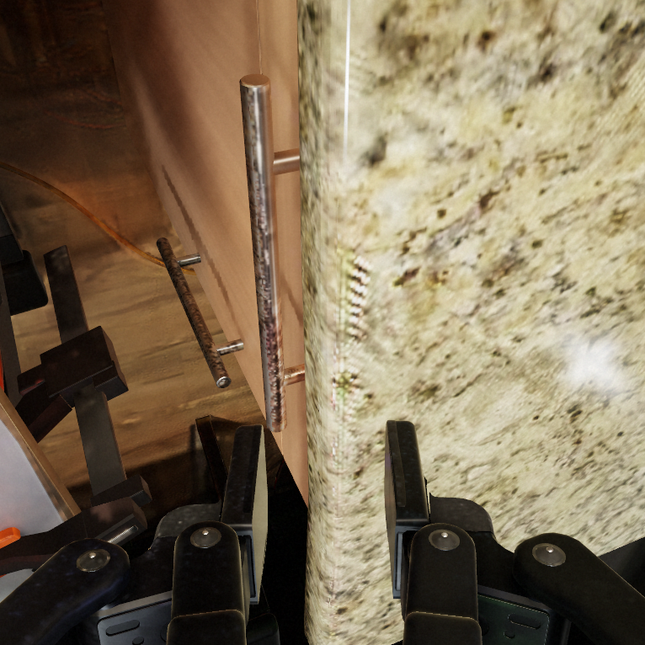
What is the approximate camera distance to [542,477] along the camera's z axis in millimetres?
400

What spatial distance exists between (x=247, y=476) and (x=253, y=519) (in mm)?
12

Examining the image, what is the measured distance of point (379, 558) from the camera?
1.265ft

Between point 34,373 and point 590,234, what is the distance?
13.60 inches

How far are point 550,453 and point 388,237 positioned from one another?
0.201m

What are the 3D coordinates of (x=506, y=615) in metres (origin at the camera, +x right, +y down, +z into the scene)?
(0.032, 0.051, 0.123)

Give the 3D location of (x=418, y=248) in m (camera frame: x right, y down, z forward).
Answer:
(0.033, -0.025, 0.252)

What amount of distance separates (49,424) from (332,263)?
10.96 inches

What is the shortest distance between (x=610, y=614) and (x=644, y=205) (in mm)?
214

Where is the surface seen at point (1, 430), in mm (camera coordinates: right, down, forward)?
(-150, 51, 338)

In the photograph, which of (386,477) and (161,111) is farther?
(161,111)

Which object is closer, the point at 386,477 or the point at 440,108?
the point at 386,477

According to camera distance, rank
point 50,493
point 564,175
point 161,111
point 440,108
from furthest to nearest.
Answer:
point 161,111 > point 50,493 > point 564,175 > point 440,108

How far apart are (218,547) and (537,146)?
17.8 cm

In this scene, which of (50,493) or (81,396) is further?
(81,396)

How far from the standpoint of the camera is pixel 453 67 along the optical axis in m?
0.213

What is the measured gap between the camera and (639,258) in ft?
1.005

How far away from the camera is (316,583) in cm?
40.3

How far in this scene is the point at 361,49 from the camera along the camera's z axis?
198 mm

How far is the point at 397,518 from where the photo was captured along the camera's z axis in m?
0.138

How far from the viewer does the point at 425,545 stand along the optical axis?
0.419ft

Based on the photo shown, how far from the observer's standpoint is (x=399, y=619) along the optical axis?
448 mm

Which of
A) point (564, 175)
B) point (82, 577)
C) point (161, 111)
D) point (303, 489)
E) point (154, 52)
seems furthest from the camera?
point (161, 111)
